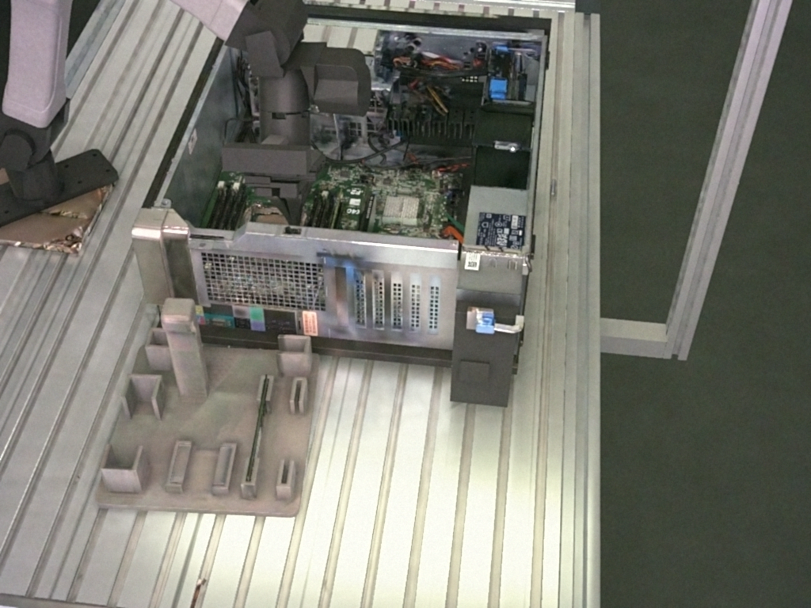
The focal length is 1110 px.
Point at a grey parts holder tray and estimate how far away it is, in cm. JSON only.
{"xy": [180, 398], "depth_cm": 122.1}
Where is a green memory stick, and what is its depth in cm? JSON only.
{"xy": [255, 447], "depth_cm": 114.9}
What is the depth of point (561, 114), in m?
1.599
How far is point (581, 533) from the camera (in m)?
1.132
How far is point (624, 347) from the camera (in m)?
1.377
